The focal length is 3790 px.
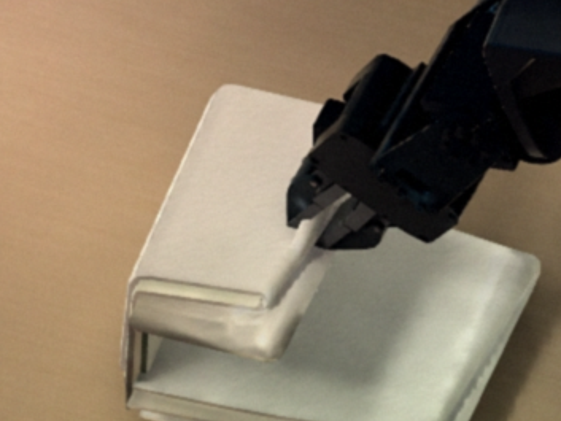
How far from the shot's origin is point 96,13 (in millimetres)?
2257

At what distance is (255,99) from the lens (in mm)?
2071

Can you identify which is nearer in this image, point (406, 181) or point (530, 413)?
point (406, 181)

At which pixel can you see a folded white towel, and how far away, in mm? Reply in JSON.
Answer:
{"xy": [243, 264], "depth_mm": 2004}

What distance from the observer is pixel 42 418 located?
6.860 feet

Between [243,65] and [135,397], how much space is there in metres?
0.263

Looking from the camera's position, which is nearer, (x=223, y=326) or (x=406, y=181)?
(x=406, y=181)

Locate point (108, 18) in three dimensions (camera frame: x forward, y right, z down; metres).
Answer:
(2.254, -0.102, -0.114)

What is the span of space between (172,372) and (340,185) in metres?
0.182

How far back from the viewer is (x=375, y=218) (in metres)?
1.976

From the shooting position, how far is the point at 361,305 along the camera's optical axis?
2.081 metres

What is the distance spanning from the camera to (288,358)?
6.766ft

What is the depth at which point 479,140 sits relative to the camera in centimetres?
179.6

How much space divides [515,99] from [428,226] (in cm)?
16.8

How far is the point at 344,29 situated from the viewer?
7.353 ft

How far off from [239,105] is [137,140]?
145 millimetres

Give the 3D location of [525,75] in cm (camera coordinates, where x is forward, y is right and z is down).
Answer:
(175.8, 11.4, -6.3)
